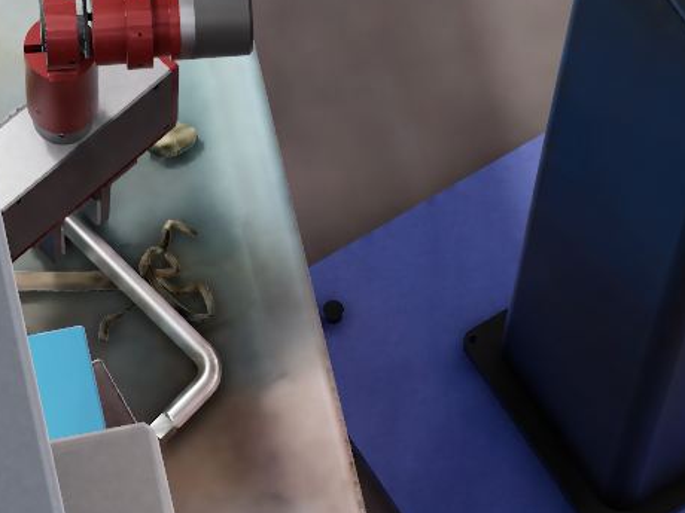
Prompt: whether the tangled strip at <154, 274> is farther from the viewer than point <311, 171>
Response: no

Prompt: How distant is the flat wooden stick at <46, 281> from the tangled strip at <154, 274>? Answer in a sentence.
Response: distance from the tangled strip at <154, 274> to the flat wooden stick at <46, 281> is roughly 0.2 ft

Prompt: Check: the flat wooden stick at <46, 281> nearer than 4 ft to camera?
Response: no

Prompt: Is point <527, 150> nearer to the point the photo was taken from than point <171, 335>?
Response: no

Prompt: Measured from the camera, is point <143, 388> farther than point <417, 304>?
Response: no

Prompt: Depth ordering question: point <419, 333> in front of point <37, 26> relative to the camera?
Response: no

